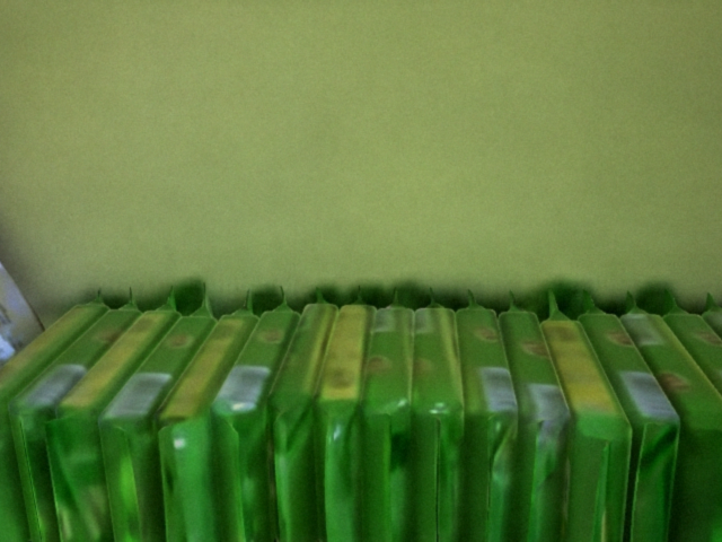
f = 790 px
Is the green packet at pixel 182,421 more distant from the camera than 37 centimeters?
no
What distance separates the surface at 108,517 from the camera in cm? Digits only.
23.2
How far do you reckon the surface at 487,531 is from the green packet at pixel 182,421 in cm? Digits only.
8.9
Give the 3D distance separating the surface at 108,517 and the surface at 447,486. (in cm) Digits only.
10.0
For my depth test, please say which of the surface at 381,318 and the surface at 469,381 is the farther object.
surface at 381,318
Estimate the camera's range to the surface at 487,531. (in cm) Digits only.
21.8
